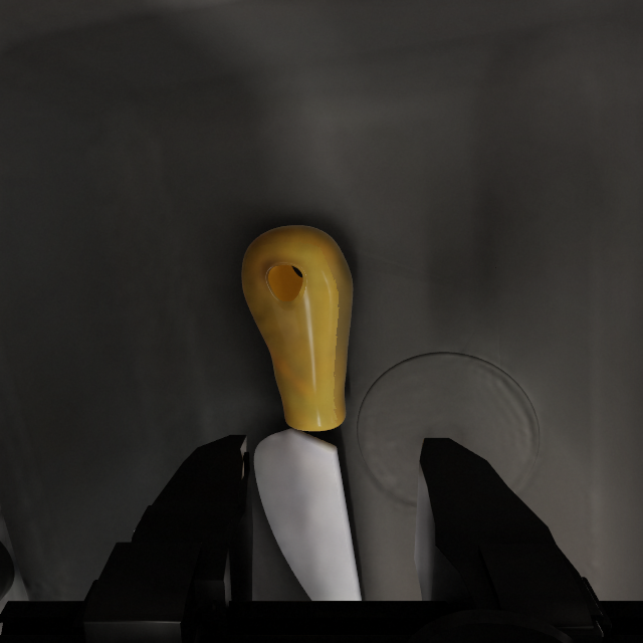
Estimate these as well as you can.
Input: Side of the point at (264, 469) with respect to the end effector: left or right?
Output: Left
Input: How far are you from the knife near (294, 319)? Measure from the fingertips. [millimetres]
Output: 44 millimetres
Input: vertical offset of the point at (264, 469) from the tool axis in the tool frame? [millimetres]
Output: 26 millimetres down
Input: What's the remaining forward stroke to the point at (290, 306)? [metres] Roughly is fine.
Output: 0.03 metres
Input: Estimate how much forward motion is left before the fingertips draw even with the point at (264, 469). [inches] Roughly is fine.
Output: 2 inches
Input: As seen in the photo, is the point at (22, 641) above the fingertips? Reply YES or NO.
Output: NO
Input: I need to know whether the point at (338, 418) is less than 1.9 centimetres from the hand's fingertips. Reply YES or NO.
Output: NO
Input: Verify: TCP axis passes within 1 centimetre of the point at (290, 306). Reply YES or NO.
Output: NO
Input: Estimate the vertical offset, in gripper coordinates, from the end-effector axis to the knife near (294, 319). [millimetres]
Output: 24 millimetres up
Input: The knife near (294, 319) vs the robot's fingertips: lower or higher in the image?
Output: Higher
